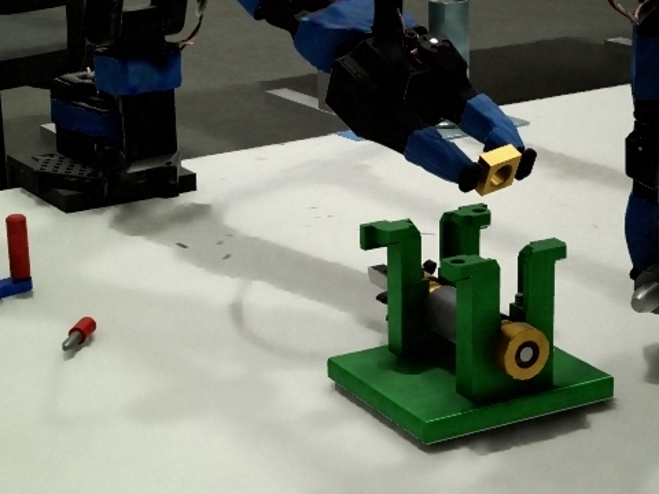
distance camera the bushing at (510, 332)
1. 3.0 inches 2. 30.0 inches 3. 6.5 inches 4. 13.9 inches
Answer:
2
Checking: how far is the bolt at (84, 332) from my camera right now?
1. 35.1 inches 2. 60.9 inches
Answer:
1
The point at (562, 454) or the point at (95, 166): which one is farther away from the camera?
1. the point at (95, 166) 2. the point at (562, 454)
Answer:
1
What's the depth of the block at (507, 161) in this frame?
1. 34.3 inches 2. 61.0 inches
Answer:
1
Check: the point at (184, 384) nearer than 60 inches to camera?
1. No 2. Yes
Answer:
2
what depth is the point at (33, 273) at
1. 39.9 inches 2. 22.2 inches
Answer:
1
